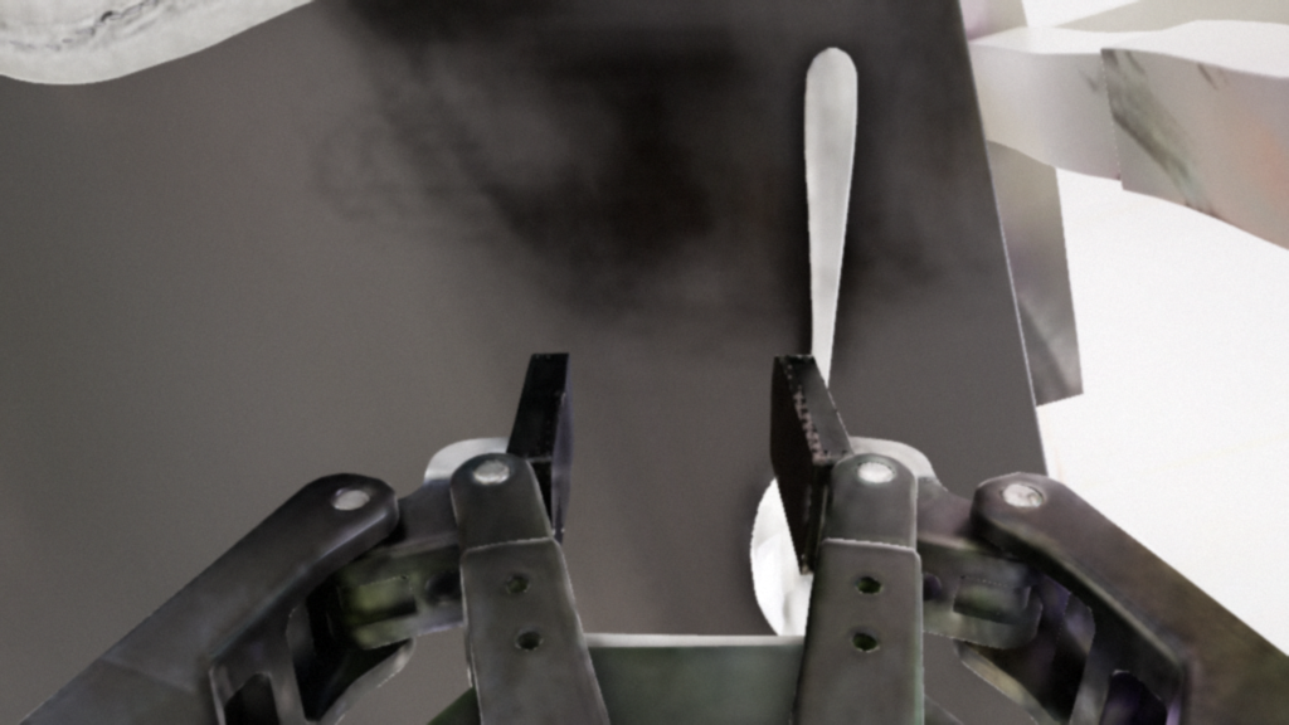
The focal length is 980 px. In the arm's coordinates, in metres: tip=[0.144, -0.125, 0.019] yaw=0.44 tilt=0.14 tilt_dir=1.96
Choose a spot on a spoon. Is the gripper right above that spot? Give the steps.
Spoon: at (823, 108)
Where the gripper would land: (659, 273)
Error right in the picture ≈ 0.044 m
Error up in the picture ≈ 0.046 m
Picture right, in the arm's axes = (cos(yaw), sin(yaw)) = (cos(0.44), sin(0.44)) = (0.905, 0.426)
Picture up, in the arm's axes = (-sin(yaw), cos(yaw)) = (-0.426, 0.905)
Move = error right × picture right + error up × picture up = 0.044 × (0.905, 0.426) + 0.046 × (-0.426, 0.905) = (0.020, 0.060) m
New position = tip + move = (0.144, -0.125) + (0.020, 0.060) = (0.164, -0.065) m
Distance to move = √(0.020² + 0.060²) = 0.063 m
Lined up (within 0.02 m)? 0.063 ≥ 0.02, so no
